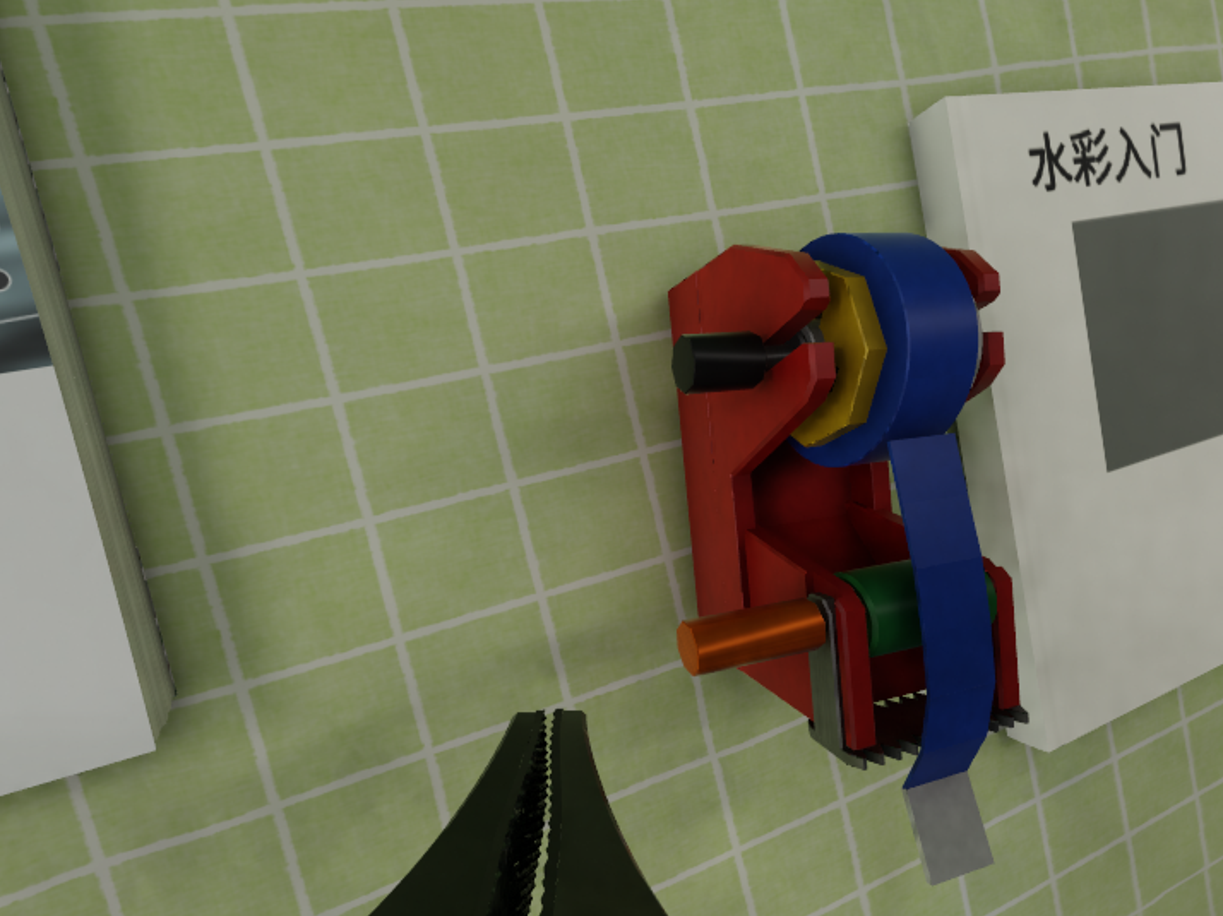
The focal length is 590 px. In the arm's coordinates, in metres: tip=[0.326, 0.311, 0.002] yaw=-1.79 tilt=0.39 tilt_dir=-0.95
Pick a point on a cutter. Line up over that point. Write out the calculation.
Cutter: pixel (888, 721)
Going straight down, the gripper lands at: (509, 640)
Error right in the picture: about 0.091 m
Error up in the picture: about -0.007 m
Picture right, in the arm's axes = (cos(yaw), sin(yaw)) = (cos(-1.79), sin(-1.79)) = (-0.217, -0.976)
Picture up, in the arm's axes = (-sin(yaw), cos(yaw)) = (0.976, -0.217)
Move = error right * picture right + error up * picture up = 0.091 * (-0.217, -0.976) + (-0.007) * (0.976, -0.217) = (-0.027, -0.087) m
Goal = tip + move = (0.326, 0.311) + (-0.027, -0.087) = (0.299, 0.224) m
Distance to move = sqrt((-0.027)^2 + (-0.087)^2) = 0.091 m
Lined up to begin with (within 0.02 m)? 0.091 >= 0.02, so no
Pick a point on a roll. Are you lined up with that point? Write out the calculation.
Roll: pixel (936, 377)
Going straight down, the gripper lands at: (509, 640)
Error right in the picture: about 0.087 m
Error up in the picture: about 0.081 m
Picture right, in the arm's axes = (cos(yaw), sin(yaw)) = (cos(-1.79), sin(-1.79)) = (-0.217, -0.976)
Picture up, in the arm's axes = (-sin(yaw), cos(yaw)) = (0.976, -0.217)
Move = error right * picture right + error up * picture up = 0.087 * (-0.217, -0.976) + 0.081 * (0.976, -0.217) = (0.060, -0.102) m
Goal = tip + move = (0.326, 0.311) + (0.060, -0.102) = (0.386, 0.209) m
Distance to move = sqrt(0.060^2 + (-0.102)^2) = 0.118 m
Lined up (within 0.02 m)? 0.118 >= 0.02, so no
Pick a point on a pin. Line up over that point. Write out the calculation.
Pin: pixel (783, 618)
Going straight down, the gripper lands at: (509, 640)
Error right in the picture: about 0.056 m
Error up in the picture: about 0.024 m
Picture right, in the arm's axes = (cos(yaw), sin(yaw)) = (cos(-1.79), sin(-1.79)) = (-0.217, -0.976)
Picture up, in the arm's axes = (-sin(yaw), cos(yaw)) = (0.976, -0.217)
Move = error right * picture right + error up * picture up = 0.056 * (-0.217, -0.976) + 0.024 * (0.976, -0.217) = (0.011, -0.060) m
Goal = tip + move = (0.326, 0.311) + (0.011, -0.060) = (0.337, 0.251) m
Distance to move = sqrt(0.011^2 + (-0.060)^2) = 0.061 m
Lined up to begin with (within 0.02 m)? 0.061 >= 0.02, so no
